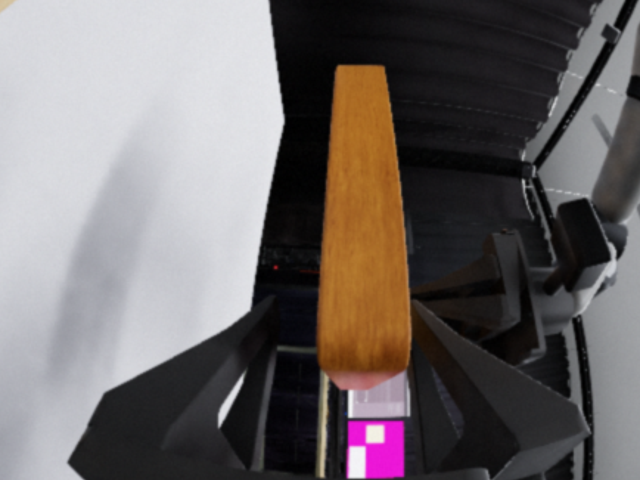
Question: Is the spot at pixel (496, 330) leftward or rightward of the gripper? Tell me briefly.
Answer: Hmm, right.

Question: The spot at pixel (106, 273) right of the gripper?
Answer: Nope

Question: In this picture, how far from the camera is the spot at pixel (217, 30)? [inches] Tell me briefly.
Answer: About 10.5in from the camera.

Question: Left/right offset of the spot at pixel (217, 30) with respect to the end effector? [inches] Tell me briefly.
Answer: Roughly 5.5in left.

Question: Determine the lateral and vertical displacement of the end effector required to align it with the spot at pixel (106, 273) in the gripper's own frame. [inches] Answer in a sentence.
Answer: The alignment correction needed for the spot at pixel (106, 273) in gripper coordinates is 5.7in left and 0.5in down.

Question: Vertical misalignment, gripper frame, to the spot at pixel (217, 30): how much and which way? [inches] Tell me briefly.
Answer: A correction of 6.0in up.

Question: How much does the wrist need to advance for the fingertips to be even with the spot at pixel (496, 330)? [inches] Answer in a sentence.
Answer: It's 1.9in.

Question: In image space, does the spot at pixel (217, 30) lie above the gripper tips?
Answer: Yep.

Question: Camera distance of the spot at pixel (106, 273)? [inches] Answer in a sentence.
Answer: It's about 6.0in away.

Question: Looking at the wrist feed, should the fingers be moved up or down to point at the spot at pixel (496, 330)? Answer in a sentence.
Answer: Shift down, then it points at the spot at pixel (496, 330).

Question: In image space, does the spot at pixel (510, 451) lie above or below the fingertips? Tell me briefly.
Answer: The spot at pixel (510, 451) appears below the fingertips in the picture.

